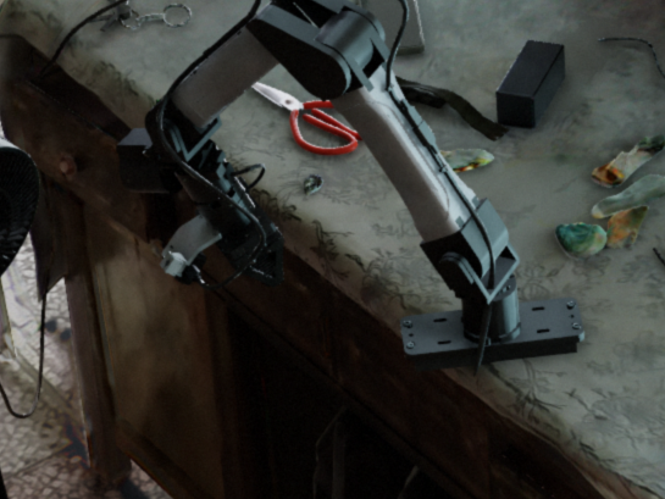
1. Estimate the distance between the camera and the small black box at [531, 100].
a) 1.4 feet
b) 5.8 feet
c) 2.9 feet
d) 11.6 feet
d
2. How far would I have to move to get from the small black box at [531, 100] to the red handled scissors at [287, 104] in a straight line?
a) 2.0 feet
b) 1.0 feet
b
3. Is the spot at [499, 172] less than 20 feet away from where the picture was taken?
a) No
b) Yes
b
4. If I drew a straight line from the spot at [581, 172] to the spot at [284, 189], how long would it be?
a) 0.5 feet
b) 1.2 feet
b
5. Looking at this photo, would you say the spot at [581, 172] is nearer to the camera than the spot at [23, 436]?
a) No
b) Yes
b
